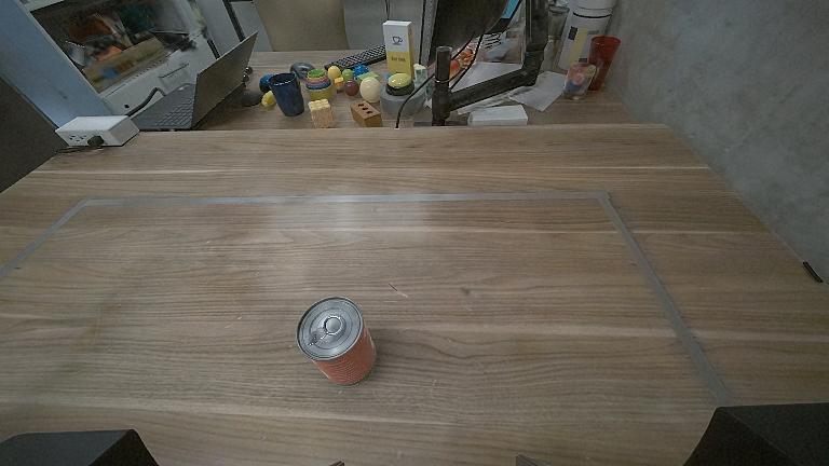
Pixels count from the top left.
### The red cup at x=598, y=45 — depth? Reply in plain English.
Along the camera's viewing axis, the red cup at x=598, y=45 is 844 millimetres out.

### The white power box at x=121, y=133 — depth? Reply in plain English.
Along the camera's viewing axis, the white power box at x=121, y=133 is 732 millimetres out.

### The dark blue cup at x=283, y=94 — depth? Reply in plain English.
Along the camera's viewing axis, the dark blue cup at x=283, y=94 is 857 millimetres out.

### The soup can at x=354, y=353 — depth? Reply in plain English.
Along the camera's viewing axis, the soup can at x=354, y=353 is 294 millimetres out.

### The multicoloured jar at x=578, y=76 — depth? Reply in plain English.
Along the camera's viewing axis, the multicoloured jar at x=578, y=76 is 846 millimetres out.

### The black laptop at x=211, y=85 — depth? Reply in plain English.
Along the camera's viewing axis, the black laptop at x=211, y=85 is 830 millimetres out.

